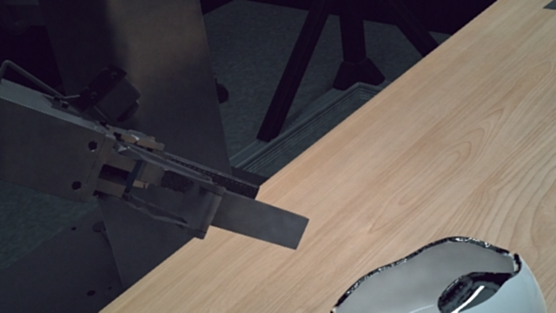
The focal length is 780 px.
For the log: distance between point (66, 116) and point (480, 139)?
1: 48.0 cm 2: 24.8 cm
1: 48.0 cm
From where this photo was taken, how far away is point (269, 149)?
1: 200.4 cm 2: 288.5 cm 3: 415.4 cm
1: 200.4 cm
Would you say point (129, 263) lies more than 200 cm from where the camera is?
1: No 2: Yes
1: No
